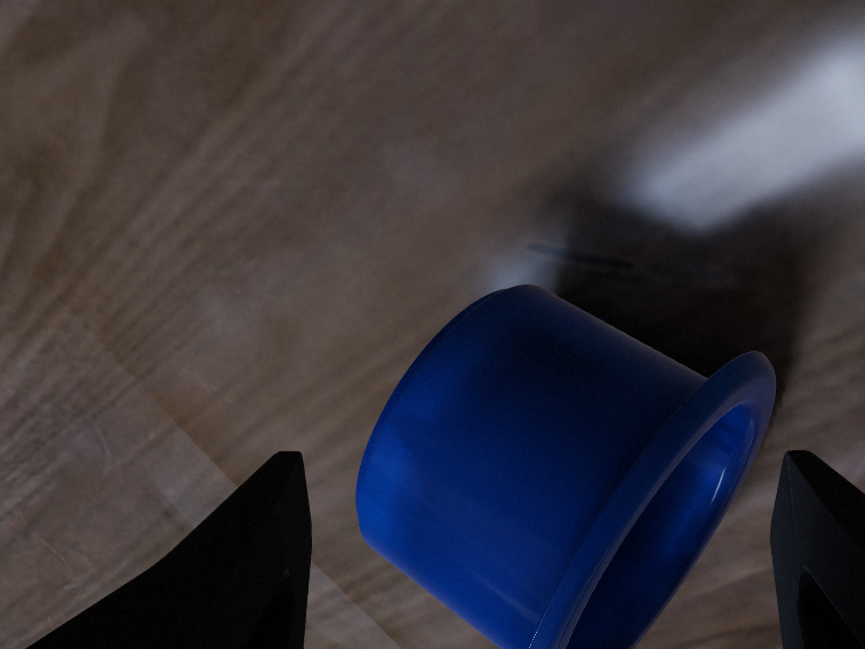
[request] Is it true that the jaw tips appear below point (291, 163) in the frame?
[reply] yes
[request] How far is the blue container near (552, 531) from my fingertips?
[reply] 0.045 metres
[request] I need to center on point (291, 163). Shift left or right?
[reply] left
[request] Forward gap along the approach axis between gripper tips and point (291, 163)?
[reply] 0.119 metres
